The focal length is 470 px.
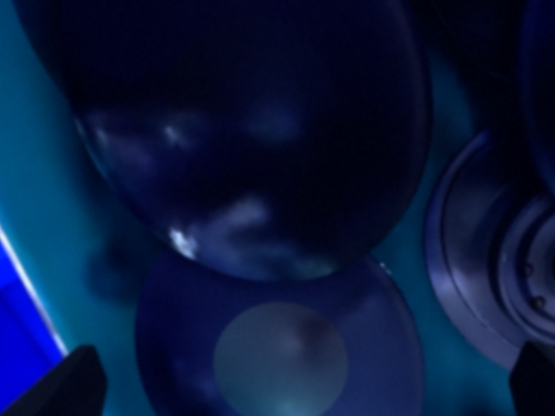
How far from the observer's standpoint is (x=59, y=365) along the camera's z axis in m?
0.089

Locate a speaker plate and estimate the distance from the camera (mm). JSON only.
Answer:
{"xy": [237, 391], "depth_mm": 116}

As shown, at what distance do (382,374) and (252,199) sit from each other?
0.178ft

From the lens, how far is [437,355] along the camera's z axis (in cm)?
12.8

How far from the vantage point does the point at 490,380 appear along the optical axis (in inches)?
5.08

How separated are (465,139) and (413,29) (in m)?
0.042

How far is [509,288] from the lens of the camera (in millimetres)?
117

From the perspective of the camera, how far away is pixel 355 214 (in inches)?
3.99

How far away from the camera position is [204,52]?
0.090 m

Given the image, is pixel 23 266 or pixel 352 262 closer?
pixel 352 262

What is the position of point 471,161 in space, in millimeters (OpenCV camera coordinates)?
(47, -11, 115)

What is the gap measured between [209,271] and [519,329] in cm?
8.1

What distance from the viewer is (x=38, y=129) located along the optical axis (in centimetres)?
12.2

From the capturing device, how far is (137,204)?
10.1 centimetres

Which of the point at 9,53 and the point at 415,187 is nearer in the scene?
the point at 415,187

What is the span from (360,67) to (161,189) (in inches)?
1.84

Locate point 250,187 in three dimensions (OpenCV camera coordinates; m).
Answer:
(-0.005, -0.004, 0.100)
